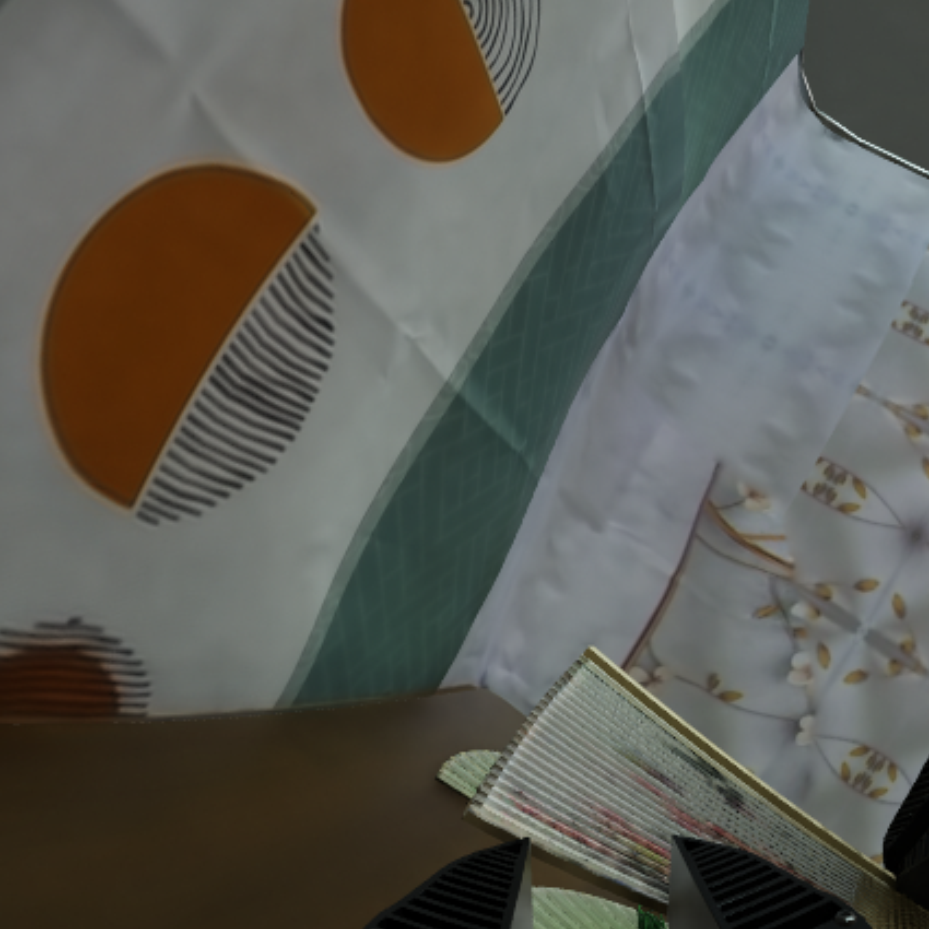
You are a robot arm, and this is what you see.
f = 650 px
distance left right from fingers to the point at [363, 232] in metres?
0.100 m left
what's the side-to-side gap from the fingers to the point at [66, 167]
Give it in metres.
0.162 m left
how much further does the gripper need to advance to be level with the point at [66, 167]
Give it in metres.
0.009 m
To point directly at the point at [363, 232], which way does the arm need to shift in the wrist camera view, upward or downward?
Up
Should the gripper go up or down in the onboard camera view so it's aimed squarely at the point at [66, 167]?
Up
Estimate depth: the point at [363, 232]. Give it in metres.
0.283 m
